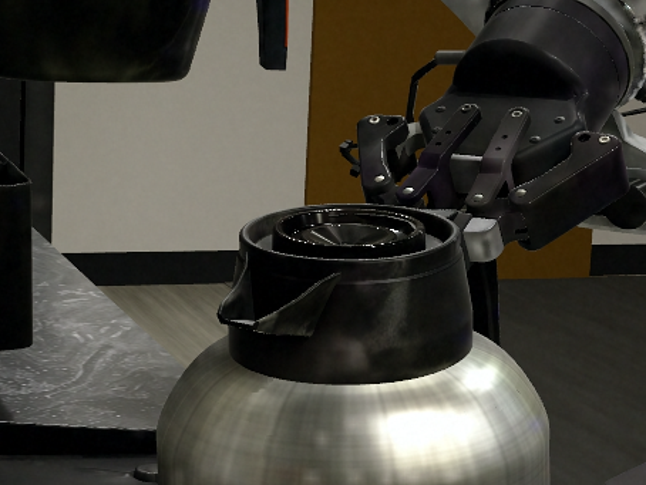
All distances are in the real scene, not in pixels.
Please give distance of pixel [315, 464] from pixel [480, 104].
24.3 cm.
Pixel [480, 104] and pixel [431, 465]: which is further from the camera?
Pixel [480, 104].
Guess how far pixel [12, 57] is from the lens.
99.3 cm.
how far away is pixel [111, 67] from the camera in this shot
99.4 cm.
Would you say pixel [315, 464] sits under 96 cm away from the camera?
Yes.
Please tell me the depth of pixel [480, 101] as seen from the camera.
93.7 cm.
